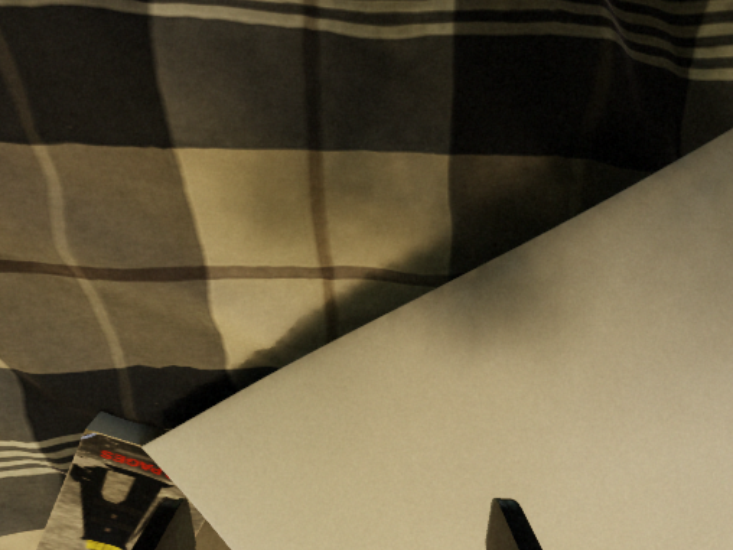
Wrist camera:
1. With respect to the gripper, is point <683, 517> located on the left or on the right? Answer in JSON.
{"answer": "right"}
2. With respect to the gripper, is point <681, 214> located on the left or on the right? Answer in JSON.
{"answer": "right"}
3. With respect to the gripper, is point <299, 312> located on the left or on the right? Answer in JSON.
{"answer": "left"}
4. wrist cam: point <683, 517> above or below the jaws' center line, how far
Report lengths in millimetres. Answer in JSON. Count up as positive.
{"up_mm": -45}
5. How far above or below the gripper's pointing line is point <681, 214> in the wrist camera image in millimetres? Answer in JSON. Count up as positive.
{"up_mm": 82}
